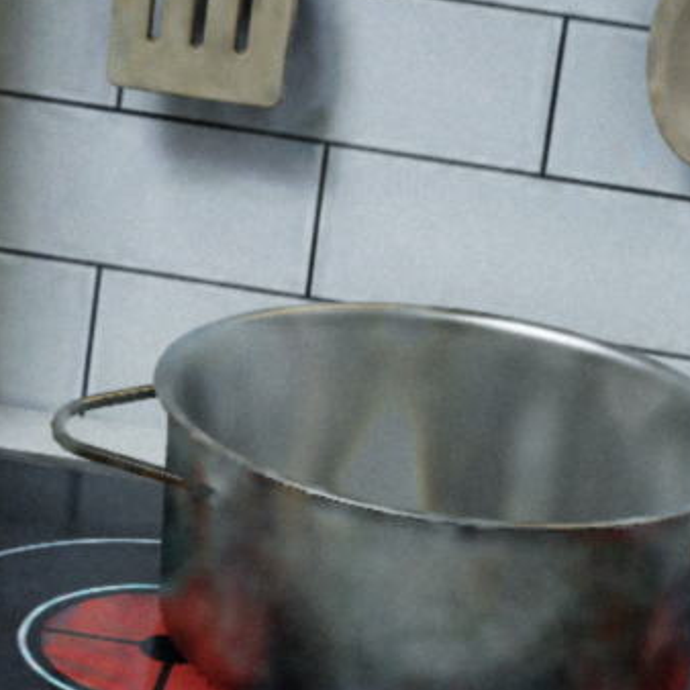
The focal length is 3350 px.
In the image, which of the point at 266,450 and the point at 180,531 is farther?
the point at 266,450

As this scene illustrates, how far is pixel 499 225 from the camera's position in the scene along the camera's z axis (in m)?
0.77

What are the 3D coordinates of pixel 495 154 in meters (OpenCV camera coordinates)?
(0.034, -0.043, 0.761)

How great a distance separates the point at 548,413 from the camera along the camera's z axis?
0.72 meters

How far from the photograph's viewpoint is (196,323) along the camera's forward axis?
30.74 inches

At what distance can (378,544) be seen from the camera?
61.5cm

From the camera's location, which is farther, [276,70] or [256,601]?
[276,70]

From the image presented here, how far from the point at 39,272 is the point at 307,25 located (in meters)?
0.09

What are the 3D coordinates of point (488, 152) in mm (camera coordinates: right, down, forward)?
(33, -44, 761)

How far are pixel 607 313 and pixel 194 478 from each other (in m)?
0.16

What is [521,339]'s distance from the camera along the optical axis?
0.72 meters

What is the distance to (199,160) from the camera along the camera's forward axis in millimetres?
769

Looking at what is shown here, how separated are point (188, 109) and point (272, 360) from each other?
0.277ft

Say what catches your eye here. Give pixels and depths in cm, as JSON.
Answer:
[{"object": "metal pot", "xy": [478, 603], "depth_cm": 61.8}]

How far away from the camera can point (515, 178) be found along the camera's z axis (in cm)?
76.2

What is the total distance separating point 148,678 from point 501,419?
113 mm

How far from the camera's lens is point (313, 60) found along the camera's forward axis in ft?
2.49

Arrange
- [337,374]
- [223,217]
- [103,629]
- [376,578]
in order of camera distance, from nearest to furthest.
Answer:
[376,578] < [103,629] < [337,374] < [223,217]
